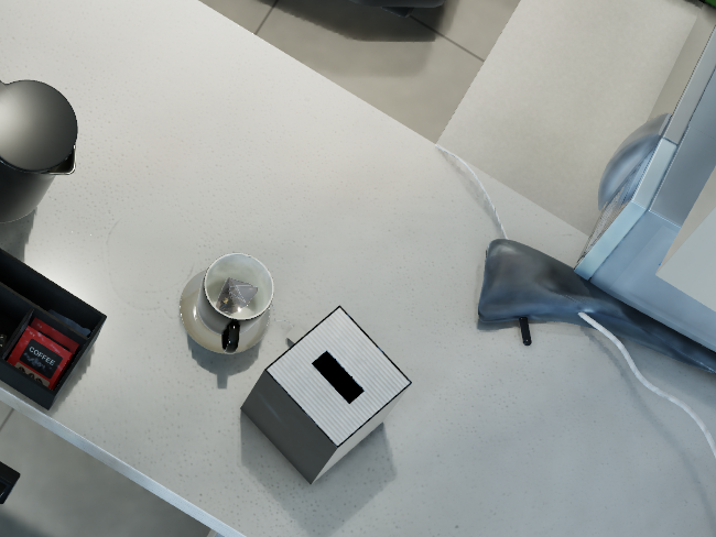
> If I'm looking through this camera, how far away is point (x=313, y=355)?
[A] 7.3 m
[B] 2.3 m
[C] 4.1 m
C
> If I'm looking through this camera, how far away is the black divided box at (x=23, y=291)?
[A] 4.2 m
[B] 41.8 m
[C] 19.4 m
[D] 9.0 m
A
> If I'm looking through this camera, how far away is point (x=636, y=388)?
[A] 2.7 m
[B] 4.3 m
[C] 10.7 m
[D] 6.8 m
B
